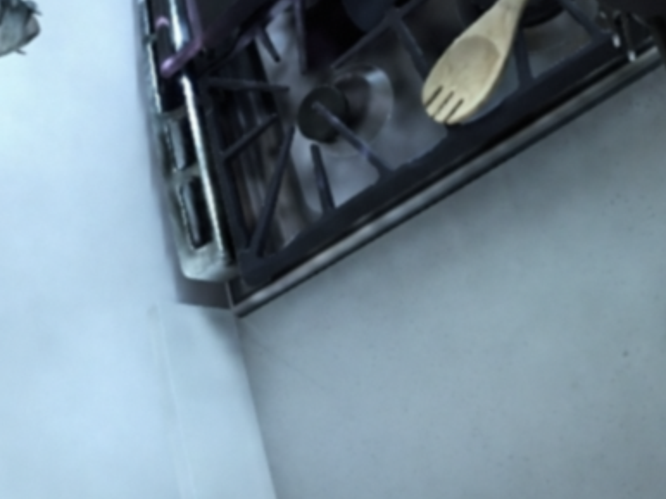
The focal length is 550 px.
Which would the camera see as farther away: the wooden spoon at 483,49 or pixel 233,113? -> pixel 233,113
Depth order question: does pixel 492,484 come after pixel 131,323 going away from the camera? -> no
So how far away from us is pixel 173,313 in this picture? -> 536 mm
